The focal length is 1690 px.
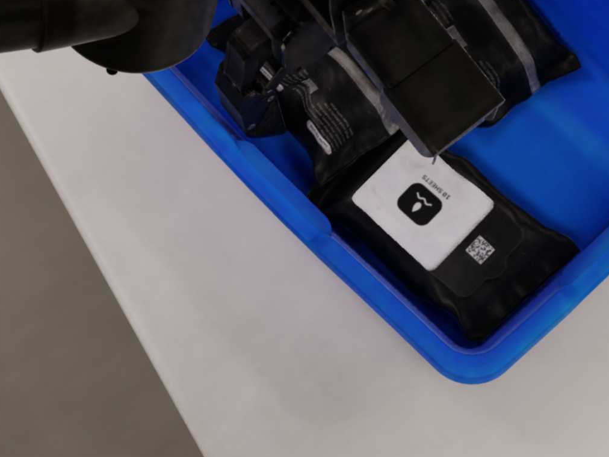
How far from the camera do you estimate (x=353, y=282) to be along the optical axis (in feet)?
2.994

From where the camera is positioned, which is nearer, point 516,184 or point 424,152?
point 424,152

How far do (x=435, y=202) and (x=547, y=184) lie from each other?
0.253ft

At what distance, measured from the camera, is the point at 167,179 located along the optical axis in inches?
40.13

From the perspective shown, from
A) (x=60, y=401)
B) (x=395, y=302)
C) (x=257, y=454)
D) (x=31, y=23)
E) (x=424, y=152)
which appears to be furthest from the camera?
(x=60, y=401)

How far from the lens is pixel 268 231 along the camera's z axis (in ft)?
3.300

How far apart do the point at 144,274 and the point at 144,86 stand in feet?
0.393

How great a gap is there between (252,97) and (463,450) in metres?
0.235

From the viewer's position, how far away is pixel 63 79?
1042 mm

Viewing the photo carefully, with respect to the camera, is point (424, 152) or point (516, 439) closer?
point (424, 152)

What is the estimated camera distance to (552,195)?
3.271 ft

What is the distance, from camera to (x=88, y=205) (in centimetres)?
101.8

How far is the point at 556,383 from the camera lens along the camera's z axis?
0.969 m

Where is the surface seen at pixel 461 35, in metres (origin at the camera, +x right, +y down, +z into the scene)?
(0.093, -0.113, 0.994)

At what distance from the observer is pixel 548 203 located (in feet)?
3.267

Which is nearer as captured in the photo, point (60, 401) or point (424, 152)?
point (424, 152)

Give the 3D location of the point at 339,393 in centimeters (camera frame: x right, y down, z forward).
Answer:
(2.0, 9.5, 97.6)

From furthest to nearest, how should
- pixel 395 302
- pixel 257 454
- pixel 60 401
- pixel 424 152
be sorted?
1. pixel 60 401
2. pixel 257 454
3. pixel 395 302
4. pixel 424 152

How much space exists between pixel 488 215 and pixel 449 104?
17.5 cm

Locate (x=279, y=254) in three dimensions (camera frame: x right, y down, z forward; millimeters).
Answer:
(-15, 16, 1001)

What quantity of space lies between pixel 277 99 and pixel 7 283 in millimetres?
918

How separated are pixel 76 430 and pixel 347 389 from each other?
82.6cm

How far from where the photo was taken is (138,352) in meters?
1.769
